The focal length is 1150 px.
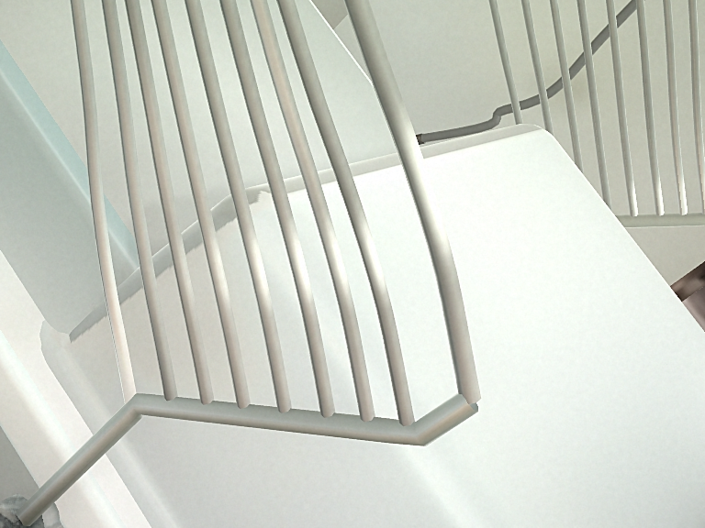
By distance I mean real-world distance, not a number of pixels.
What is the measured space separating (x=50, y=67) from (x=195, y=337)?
18.4 centimetres

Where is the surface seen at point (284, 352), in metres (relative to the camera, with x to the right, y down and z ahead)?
(-0.025, 0.033, 0.430)

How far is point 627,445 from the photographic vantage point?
19.66 inches

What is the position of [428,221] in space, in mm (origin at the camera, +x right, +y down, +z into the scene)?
(22, -12, 334)

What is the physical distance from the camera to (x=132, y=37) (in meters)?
0.38

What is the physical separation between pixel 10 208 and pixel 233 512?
0.536 feet

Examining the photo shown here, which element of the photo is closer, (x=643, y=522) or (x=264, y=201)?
(x=264, y=201)

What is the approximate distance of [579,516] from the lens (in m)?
0.44

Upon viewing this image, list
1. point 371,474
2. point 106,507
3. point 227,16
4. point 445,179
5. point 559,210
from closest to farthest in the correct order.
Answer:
point 227,16 → point 371,474 → point 106,507 → point 445,179 → point 559,210

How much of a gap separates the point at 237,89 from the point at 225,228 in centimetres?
19.1

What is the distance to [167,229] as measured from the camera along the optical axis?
38.6cm

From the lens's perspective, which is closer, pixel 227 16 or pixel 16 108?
pixel 227 16

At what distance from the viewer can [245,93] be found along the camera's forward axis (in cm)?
34.3

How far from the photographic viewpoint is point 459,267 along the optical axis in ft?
1.63

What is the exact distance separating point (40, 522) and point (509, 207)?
260 millimetres

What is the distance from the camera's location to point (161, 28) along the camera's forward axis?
1.190 ft

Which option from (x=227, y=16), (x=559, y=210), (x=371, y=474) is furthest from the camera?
(x=559, y=210)

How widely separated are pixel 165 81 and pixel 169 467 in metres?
0.20

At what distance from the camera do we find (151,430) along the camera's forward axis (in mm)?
473

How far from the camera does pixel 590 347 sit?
1.740 feet

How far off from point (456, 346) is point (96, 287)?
19.5cm

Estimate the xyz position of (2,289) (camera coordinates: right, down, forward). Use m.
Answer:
(-0.149, 0.011, 0.493)

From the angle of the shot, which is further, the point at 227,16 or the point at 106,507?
the point at 106,507
